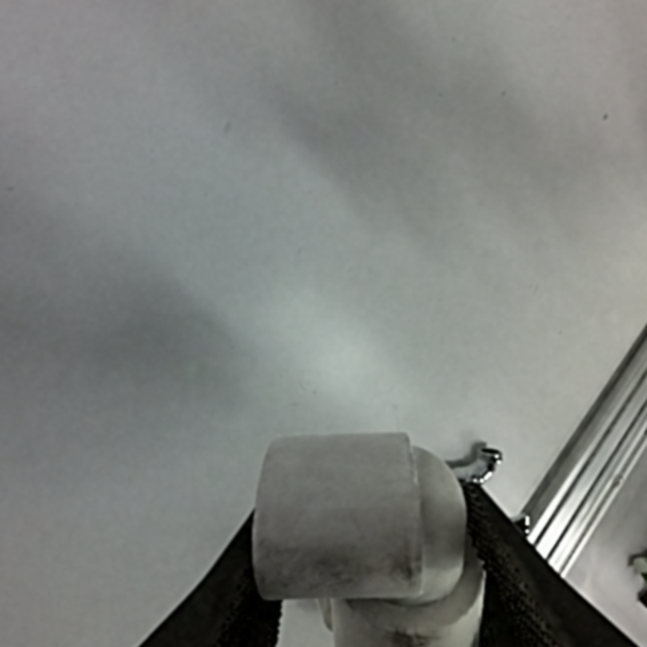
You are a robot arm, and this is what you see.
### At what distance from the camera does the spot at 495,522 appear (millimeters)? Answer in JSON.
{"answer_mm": 70}

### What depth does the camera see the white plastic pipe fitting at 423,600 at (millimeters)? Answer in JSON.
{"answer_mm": 67}

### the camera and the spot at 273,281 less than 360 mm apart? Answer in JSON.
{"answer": true}

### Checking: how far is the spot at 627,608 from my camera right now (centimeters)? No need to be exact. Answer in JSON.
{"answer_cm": 37}

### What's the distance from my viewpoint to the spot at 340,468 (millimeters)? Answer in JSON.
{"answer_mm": 69}

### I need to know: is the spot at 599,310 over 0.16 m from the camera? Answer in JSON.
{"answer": true}

